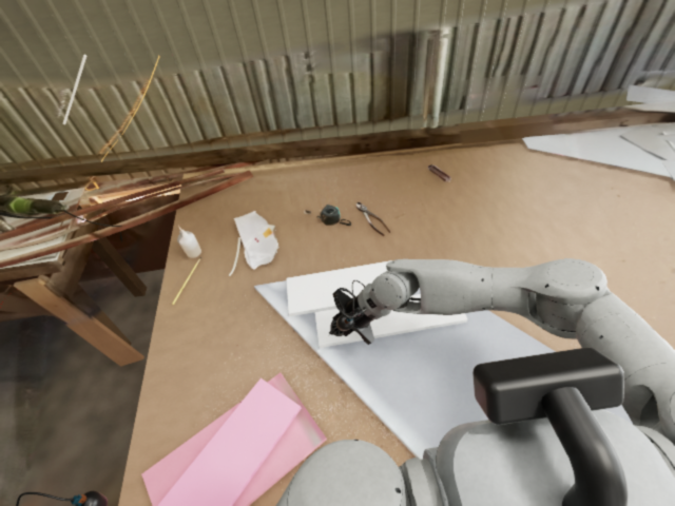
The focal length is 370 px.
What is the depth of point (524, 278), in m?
0.652
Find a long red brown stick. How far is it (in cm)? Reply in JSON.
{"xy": [25, 255], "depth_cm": 135.8}
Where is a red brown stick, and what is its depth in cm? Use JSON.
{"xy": [149, 191], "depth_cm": 154.7}
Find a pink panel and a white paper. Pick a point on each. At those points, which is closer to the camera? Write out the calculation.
Pink panel: at (213, 480), depth ≈ 81.1 cm
White paper: at (257, 241), depth ≈ 131.1 cm
Comparison: 81.1 < 131.1
Closer: pink panel
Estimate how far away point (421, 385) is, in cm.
91.7
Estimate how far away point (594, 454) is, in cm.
28.1
